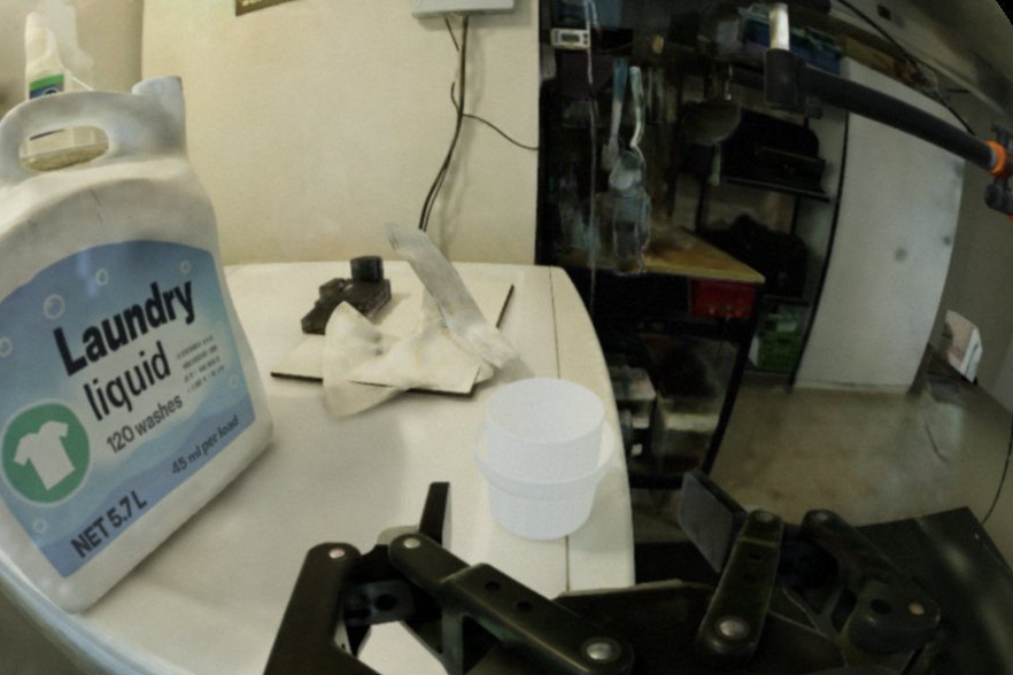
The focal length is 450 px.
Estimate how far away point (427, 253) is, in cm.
35.3
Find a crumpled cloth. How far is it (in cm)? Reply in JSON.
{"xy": [347, 344], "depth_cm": 38.3}
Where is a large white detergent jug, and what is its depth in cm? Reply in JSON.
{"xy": [59, 375], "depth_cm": 13.7}
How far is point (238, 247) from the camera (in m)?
0.874
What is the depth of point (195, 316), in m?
0.213
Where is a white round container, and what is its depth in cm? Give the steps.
Pixel: (556, 428)
Edge pixels: (506, 529), (570, 382)
Apparent span = √((570 − 506)² + (529 − 382)²) = 160 px
True span ≈ 8.4 cm
Depth = focal length × true span / apparent span = 450 × 8.4 / 160 = 23.6 cm
